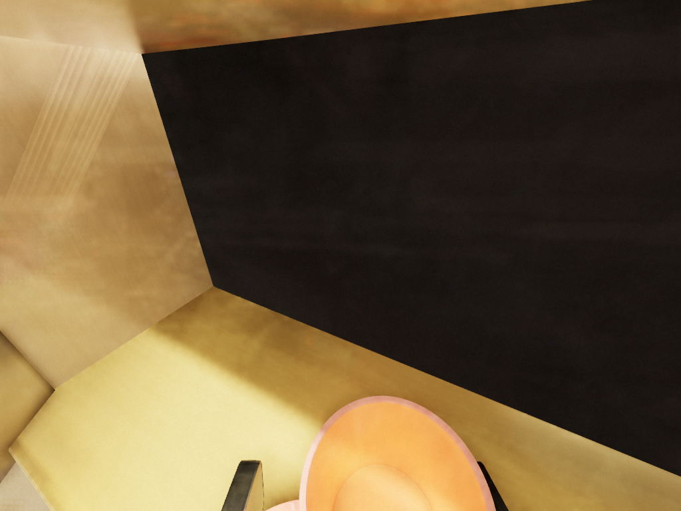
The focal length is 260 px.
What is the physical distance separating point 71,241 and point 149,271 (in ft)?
0.153

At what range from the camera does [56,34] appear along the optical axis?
10.5cm

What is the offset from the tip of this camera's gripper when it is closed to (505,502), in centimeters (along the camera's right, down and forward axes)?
(6.1, 2.3, 0.4)

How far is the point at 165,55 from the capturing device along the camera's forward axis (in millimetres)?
143

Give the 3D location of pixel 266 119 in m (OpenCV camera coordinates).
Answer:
(-0.037, -0.068, 0.132)

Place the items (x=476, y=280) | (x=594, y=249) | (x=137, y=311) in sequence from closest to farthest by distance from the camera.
(x=594, y=249) → (x=476, y=280) → (x=137, y=311)

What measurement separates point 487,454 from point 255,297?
0.175 m

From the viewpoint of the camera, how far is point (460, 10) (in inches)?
3.06

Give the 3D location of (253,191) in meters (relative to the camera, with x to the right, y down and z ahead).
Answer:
(-0.053, -0.039, 0.159)

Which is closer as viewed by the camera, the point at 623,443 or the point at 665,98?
the point at 665,98

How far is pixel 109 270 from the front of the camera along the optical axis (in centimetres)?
16.2

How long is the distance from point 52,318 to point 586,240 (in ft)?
0.832

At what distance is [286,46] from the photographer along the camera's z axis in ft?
0.365

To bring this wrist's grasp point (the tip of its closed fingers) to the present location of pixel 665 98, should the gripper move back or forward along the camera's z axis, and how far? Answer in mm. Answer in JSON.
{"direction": "back", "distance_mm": 33}

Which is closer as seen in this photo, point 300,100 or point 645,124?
point 645,124

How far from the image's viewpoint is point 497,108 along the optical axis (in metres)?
0.088

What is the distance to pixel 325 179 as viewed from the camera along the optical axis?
0.433 feet

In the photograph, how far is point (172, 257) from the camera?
196 millimetres

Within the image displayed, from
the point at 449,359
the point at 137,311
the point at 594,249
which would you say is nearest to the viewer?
the point at 594,249

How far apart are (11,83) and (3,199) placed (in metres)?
0.051

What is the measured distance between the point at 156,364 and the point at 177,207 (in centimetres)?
10.7

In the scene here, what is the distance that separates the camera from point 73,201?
0.140 meters

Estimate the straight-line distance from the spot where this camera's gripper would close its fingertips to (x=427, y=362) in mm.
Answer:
70

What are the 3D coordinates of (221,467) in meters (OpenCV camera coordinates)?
(-0.054, 0.096, 0.119)

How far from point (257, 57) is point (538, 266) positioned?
0.151m

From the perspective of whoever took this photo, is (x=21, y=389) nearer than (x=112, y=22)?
No

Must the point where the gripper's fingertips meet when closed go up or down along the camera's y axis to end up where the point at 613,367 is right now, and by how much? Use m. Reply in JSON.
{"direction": "up", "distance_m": 0.032}
